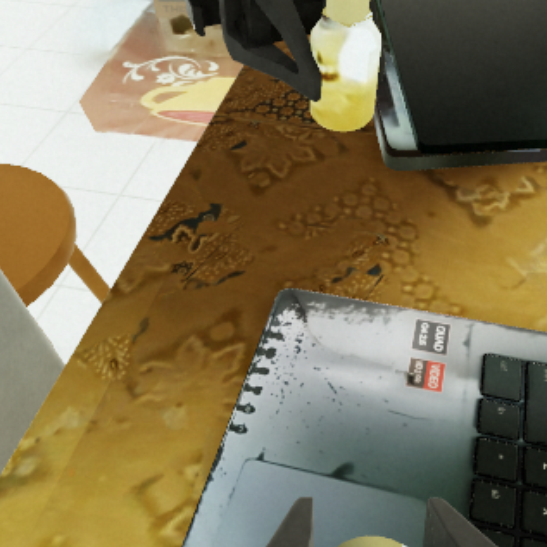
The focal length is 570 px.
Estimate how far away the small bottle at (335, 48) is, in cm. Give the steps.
Real size ≈ 3.1 cm
Edges: (311, 48), (380, 48)
Size in the image = 380 - 311 = 69 px
Distance from the camera = focal length × real size / size in the image = 570 × 3.1 / 69 = 25.6 cm
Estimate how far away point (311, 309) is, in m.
0.272
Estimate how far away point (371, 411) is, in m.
0.238
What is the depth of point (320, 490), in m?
0.218
